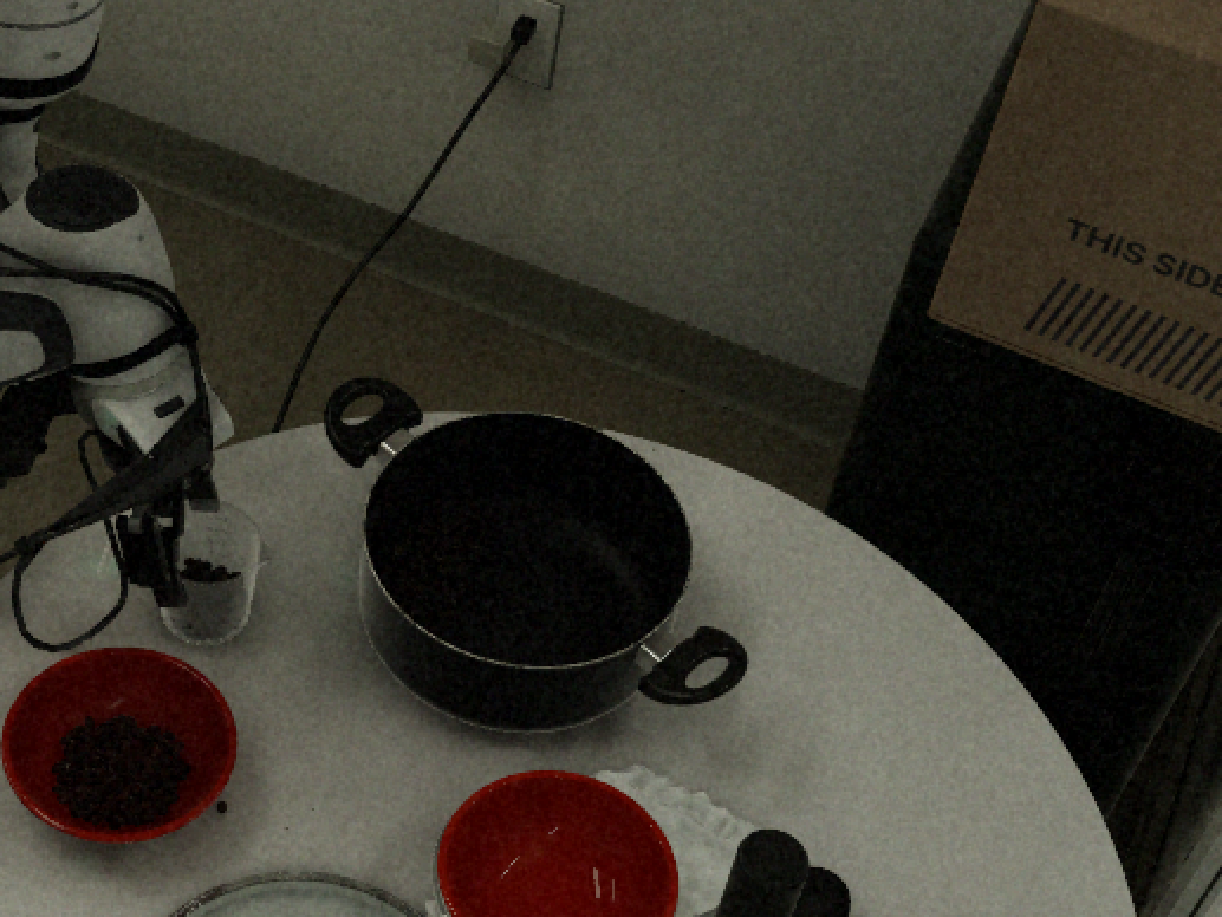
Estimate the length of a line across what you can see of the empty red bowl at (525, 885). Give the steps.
Actual size ≈ 16.4 cm
Edge pixels: (437, 875), (678, 875)
Size in pixels = 678 - 437 = 241 px
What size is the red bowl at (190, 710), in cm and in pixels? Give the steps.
Actual size ≈ 16.5 cm
Edge pixels: (0, 745), (238, 745)
Size in pixels = 238 - 0 = 238 px
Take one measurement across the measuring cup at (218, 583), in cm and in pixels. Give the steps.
Actual size ≈ 10.7 cm
Edge pixels: (204, 645), (236, 506)
Size in pixels = sqrt((236 - 204)^2 + (645 - 506)^2) = 143 px
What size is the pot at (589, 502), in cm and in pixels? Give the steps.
Actual size ≈ 25.5 cm
Edge pixels: (359, 573), (683, 510)
Size in pixels = sqrt((683 - 359)^2 + (573 - 510)^2) = 330 px
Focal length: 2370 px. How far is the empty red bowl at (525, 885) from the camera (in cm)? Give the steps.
Distance = focal length * actual size / size in pixels = 2370 * 16.4 / 241 = 161.3 cm
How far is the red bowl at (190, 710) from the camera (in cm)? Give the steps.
Distance = focal length * actual size / size in pixels = 2370 * 16.5 / 238 = 164.3 cm
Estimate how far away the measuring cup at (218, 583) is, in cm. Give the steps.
Distance = focal length * actual size / size in pixels = 2370 * 10.7 / 143 = 177.3 cm
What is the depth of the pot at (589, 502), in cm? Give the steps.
Distance = focal length * actual size / size in pixels = 2370 * 25.5 / 330 = 183.1 cm
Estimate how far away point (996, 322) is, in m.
1.754
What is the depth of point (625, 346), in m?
2.979
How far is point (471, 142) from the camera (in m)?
2.861
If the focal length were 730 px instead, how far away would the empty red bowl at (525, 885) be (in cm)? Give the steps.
Distance = focal length * actual size / size in pixels = 730 * 16.4 / 241 = 49.7 cm
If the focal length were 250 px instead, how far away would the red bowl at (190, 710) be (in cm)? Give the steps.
Distance = focal length * actual size / size in pixels = 250 * 16.5 / 238 = 17.3 cm
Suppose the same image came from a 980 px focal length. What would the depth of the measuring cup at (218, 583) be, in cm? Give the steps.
Distance = focal length * actual size / size in pixels = 980 * 10.7 / 143 = 73.3 cm
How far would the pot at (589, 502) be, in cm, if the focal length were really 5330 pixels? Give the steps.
Distance = focal length * actual size / size in pixels = 5330 * 25.5 / 330 = 411.9 cm
